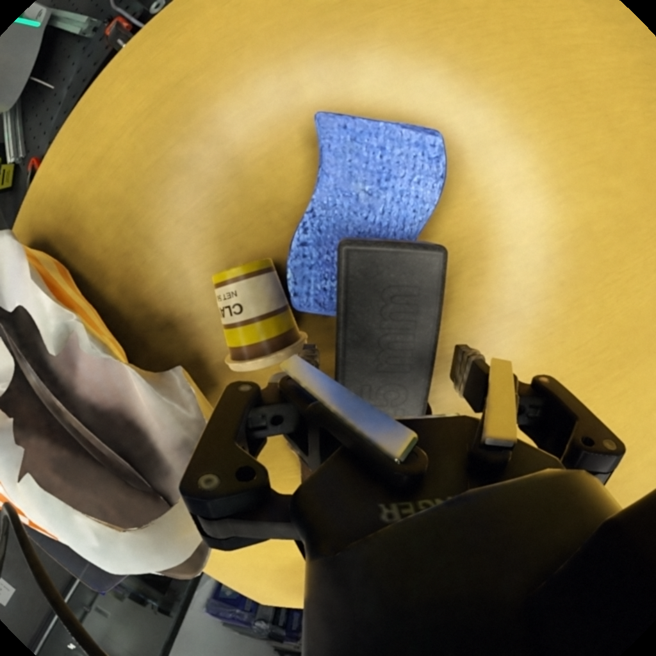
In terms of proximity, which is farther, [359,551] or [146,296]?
[146,296]

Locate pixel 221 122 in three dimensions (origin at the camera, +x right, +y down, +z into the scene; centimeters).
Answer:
(-6.6, -12.8, 15.0)

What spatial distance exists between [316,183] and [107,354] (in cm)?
16.6

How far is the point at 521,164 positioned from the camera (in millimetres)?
134

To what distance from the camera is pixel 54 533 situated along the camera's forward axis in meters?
0.126

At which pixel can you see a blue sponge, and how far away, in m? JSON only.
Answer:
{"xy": [392, 190], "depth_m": 0.137}

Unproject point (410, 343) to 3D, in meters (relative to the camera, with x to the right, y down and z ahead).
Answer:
(0.039, 0.007, 0.137)

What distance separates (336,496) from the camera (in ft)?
0.215

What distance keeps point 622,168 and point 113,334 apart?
431 millimetres

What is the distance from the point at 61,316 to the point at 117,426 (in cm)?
20.1

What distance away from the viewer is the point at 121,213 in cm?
18.3

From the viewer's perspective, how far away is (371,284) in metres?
0.129

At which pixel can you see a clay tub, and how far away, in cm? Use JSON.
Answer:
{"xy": [254, 329], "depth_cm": 15.6}

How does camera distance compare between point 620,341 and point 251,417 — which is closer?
point 251,417

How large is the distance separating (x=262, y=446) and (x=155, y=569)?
98 mm

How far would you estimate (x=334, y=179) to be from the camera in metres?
0.136

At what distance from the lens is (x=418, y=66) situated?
0.396ft

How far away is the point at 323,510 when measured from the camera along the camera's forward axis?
0.201 feet

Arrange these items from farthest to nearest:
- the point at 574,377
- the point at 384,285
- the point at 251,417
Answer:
the point at 574,377, the point at 384,285, the point at 251,417
